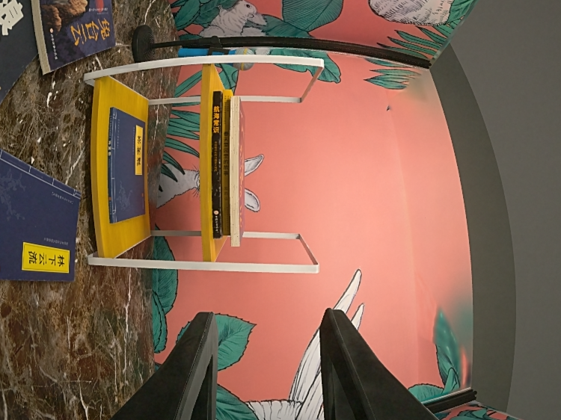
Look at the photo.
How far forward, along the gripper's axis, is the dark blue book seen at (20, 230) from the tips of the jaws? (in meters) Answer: 0.124 m
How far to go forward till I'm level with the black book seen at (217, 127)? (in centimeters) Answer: 31.2 cm
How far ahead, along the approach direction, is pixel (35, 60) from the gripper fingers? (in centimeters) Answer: 22.8 cm
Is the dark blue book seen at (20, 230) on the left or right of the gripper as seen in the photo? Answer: left
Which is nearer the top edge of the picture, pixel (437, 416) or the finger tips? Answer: the finger tips
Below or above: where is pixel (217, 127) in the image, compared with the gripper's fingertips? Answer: above
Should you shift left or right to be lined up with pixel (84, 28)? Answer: left
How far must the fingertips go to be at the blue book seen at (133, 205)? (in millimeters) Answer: 439 mm
